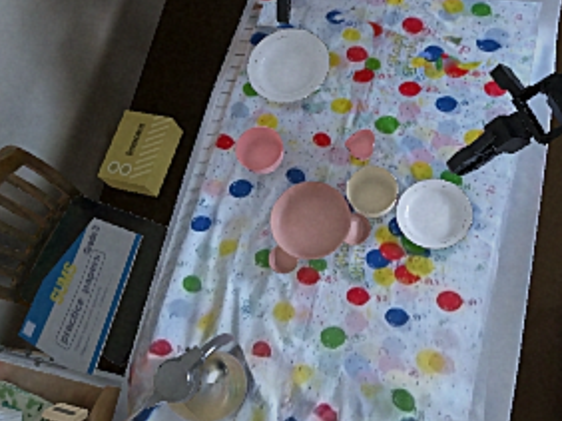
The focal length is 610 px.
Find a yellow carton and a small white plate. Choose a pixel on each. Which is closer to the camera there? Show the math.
Yellow carton: pixel (138, 168), depth ≈ 219.2 cm
Small white plate: pixel (435, 200), depth ≈ 129.6 cm
Comparison: 129.6 < 219.2
Closer to the camera: small white plate
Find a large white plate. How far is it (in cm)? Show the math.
Location: (278, 58)
Opposite edges: (251, 84), (326, 46)
Size in pixels = √((326 - 251)² + (84 - 46)²) = 84 px
Physical size ≈ 19.8 cm
Depth = focal length × physical size / size in pixels = 610 × 19.8 / 84 = 143.8 cm
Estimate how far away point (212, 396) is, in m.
1.092
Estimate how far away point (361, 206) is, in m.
1.330
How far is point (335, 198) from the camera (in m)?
1.342
